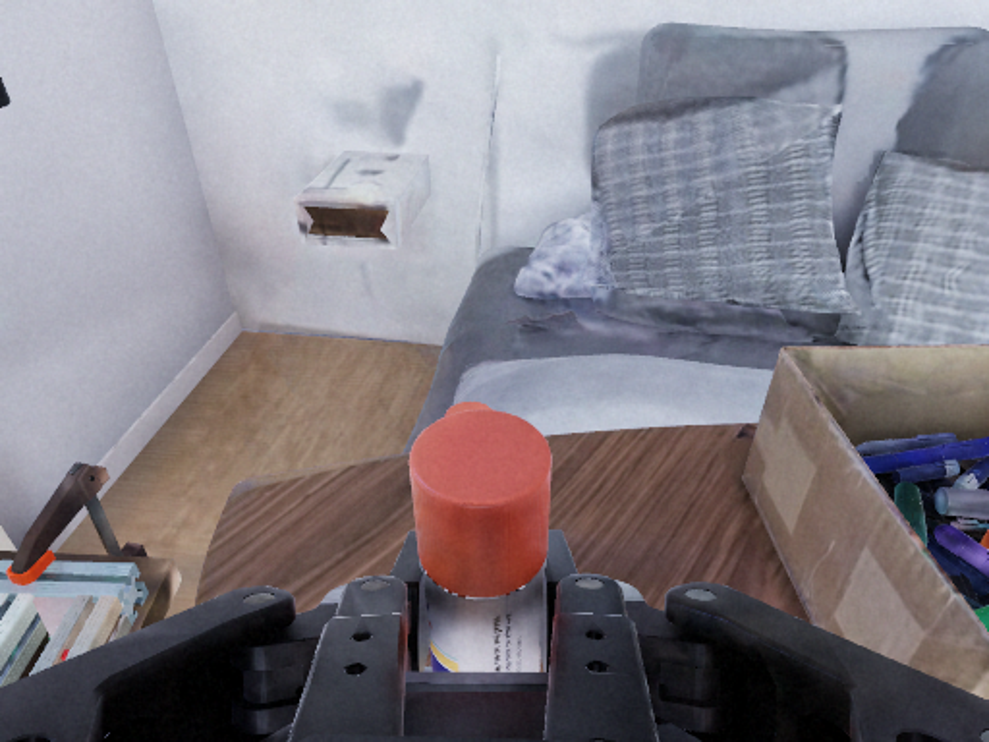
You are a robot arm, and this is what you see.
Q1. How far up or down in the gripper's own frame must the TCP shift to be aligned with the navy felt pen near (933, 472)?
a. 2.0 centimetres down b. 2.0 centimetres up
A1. a

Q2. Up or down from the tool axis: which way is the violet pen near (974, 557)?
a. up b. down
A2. b

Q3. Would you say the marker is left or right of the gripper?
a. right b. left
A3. a

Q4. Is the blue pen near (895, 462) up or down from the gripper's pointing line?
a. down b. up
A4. a

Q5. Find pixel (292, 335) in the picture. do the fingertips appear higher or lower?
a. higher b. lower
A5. b

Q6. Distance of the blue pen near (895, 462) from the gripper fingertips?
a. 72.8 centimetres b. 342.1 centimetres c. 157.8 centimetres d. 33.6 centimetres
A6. d

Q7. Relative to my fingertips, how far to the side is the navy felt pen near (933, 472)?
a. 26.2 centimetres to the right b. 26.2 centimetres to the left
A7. a

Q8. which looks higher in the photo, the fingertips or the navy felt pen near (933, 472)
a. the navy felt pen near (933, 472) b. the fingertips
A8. a

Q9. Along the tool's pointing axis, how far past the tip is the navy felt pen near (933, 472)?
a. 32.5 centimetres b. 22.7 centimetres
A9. b

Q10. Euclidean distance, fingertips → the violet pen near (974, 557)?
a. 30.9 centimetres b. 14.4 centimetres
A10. a

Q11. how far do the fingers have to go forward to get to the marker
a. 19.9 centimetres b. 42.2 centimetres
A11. a

